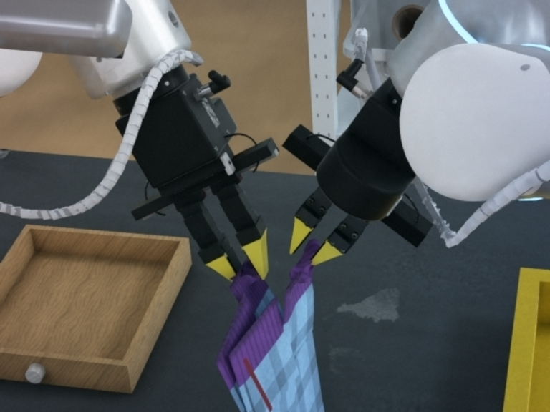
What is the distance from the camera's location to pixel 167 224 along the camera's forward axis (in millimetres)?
1642

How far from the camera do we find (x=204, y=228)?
3.611ft

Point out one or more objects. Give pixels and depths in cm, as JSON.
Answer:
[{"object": "checkered cloth", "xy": [276, 378], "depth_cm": 107.4}, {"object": "box", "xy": [95, 283], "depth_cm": 154.0}]

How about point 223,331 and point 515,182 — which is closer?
point 515,182

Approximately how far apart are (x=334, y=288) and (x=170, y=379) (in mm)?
235

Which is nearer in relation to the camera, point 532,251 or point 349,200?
point 349,200

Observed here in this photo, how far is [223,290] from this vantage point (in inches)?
59.87

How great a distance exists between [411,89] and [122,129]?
33.4cm

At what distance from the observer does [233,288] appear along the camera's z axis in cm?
107.2

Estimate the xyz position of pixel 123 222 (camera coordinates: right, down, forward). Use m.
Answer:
(-0.194, 0.021, 1.653)

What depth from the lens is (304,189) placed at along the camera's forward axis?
1.691 meters

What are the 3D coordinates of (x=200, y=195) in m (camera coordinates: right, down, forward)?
(-0.063, -0.009, 1.102)

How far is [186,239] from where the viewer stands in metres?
1.543

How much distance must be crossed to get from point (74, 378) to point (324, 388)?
0.267 meters

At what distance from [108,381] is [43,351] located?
106mm

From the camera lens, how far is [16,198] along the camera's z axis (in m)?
1.715

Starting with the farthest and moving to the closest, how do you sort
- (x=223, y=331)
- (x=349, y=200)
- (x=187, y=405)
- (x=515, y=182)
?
1. (x=223, y=331)
2. (x=187, y=405)
3. (x=349, y=200)
4. (x=515, y=182)

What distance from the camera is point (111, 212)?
1.673 metres
